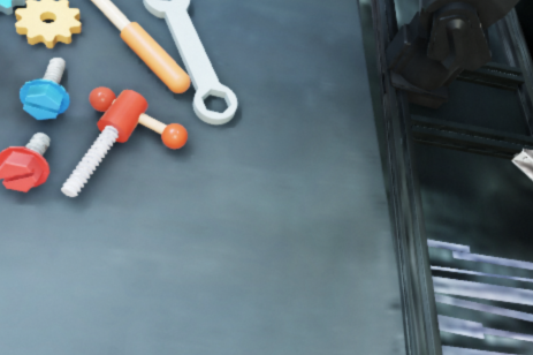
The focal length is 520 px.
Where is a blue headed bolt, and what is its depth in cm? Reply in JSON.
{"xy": [45, 98], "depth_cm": 38.8}
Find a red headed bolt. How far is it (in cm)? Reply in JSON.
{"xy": [16, 166], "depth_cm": 35.3}
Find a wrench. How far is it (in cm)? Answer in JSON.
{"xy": [183, 23], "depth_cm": 49.3}
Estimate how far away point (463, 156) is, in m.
0.51
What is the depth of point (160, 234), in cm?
38.6
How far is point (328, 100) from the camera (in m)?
0.50
